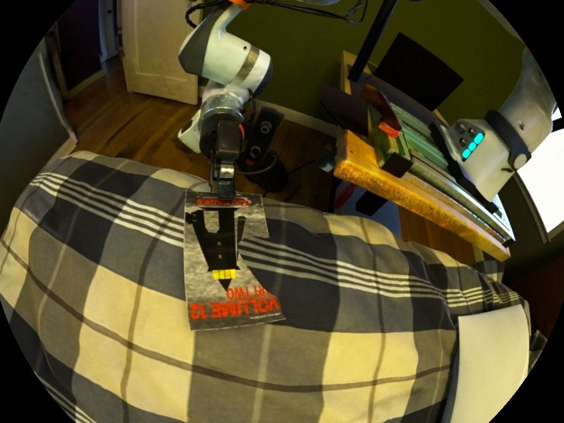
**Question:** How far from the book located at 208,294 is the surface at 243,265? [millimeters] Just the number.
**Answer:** 53

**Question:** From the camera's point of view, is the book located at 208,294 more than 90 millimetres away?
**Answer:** Yes

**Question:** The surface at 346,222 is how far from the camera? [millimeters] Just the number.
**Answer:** 358

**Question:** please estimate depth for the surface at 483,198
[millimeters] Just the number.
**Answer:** 267

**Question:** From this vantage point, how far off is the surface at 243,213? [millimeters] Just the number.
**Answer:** 260

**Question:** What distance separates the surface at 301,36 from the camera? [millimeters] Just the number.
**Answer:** 997

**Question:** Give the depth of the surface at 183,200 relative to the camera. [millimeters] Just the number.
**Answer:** 261

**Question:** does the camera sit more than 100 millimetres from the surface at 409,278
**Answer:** Yes

